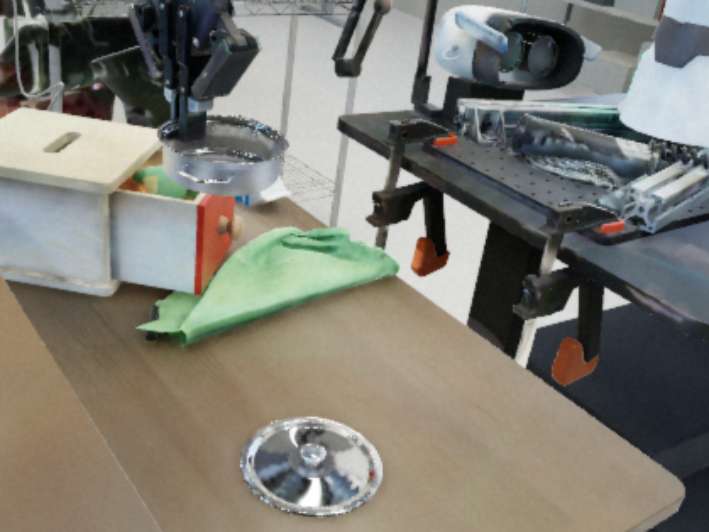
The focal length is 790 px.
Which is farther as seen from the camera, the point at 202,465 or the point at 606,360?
the point at 606,360

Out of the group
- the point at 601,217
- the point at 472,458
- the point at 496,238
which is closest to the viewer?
the point at 472,458

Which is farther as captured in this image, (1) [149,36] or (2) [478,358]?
(2) [478,358]

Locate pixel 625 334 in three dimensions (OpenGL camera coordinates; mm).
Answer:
(536, -136, -1579)

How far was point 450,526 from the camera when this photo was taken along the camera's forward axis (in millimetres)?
515

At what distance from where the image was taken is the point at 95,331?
0.657 m

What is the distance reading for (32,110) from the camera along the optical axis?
2.573ft

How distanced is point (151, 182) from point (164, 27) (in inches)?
6.02

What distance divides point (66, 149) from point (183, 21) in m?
0.200

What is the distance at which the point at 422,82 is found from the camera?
3.809 feet

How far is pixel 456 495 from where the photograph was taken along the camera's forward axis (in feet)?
1.775

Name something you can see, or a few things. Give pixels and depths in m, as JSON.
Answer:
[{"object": "headset", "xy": [505, 58], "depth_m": 1.074}, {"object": "wooden box", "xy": [29, 183], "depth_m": 0.670}, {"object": "green cloth", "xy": [258, 280], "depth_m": 0.745}, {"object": "silver pot lid", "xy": [286, 451], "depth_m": 0.552}]

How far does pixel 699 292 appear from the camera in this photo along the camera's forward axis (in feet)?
2.465

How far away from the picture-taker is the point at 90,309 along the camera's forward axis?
2.249 ft

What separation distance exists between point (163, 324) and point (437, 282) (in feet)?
5.831

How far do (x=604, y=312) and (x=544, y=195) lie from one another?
0.830 meters

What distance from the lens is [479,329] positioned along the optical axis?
1.041 metres

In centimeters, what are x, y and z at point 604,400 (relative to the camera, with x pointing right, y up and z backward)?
(43.0, -23.1, -136.7)
